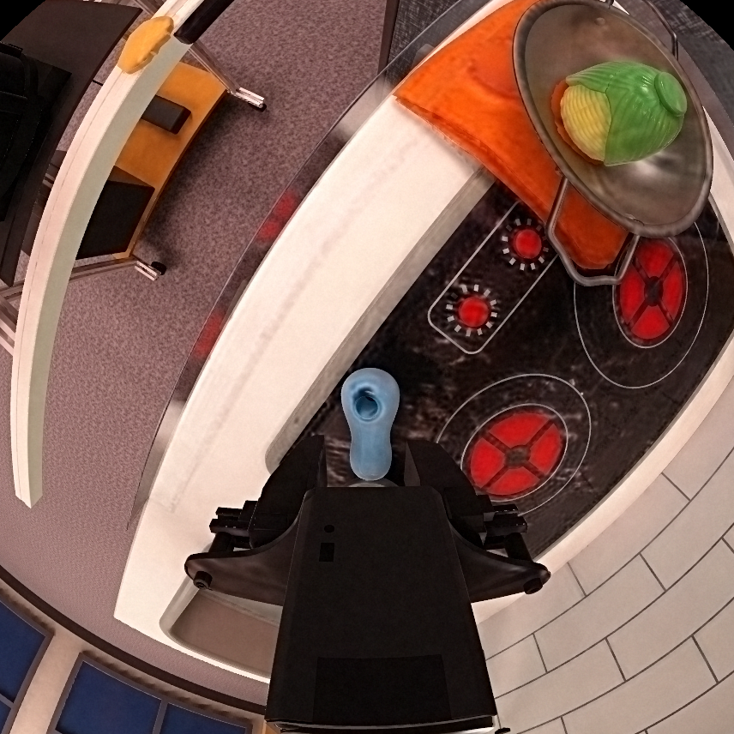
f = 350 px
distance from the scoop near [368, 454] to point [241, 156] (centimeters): 77.4
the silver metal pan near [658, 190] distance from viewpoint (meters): 0.098
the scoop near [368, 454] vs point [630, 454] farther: point [630, 454]
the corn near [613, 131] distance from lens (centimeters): 7.7
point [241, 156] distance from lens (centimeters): 64.7
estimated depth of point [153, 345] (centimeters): 79.3
